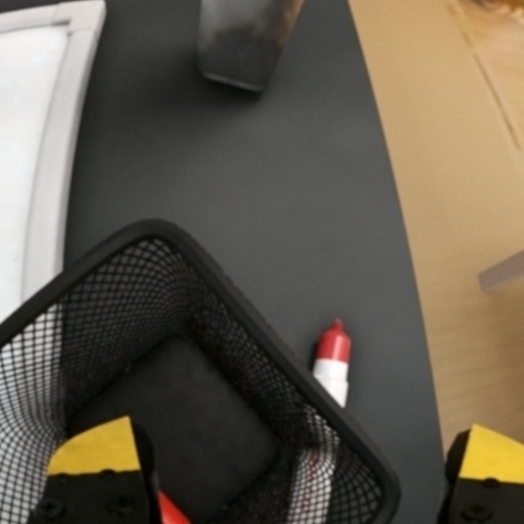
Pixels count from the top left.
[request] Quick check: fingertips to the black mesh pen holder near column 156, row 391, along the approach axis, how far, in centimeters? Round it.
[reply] That'd be 4 centimeters.
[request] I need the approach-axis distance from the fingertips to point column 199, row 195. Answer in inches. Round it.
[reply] About 3 inches.
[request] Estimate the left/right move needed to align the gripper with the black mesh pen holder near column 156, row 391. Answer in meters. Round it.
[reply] Best guess: 0.06 meters left.
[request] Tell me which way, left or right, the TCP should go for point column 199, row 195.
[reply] left
